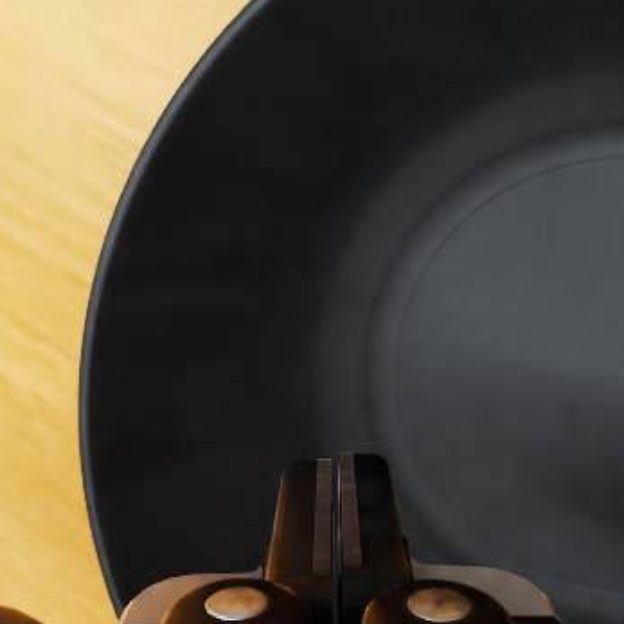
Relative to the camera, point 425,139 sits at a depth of 0.165 m.
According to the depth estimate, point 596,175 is 0.165 m from the camera.
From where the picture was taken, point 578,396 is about 0.172 m away.
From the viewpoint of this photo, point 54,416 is 0.211 m away.
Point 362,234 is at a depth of 0.174 m.
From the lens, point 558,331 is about 0.171 m away.
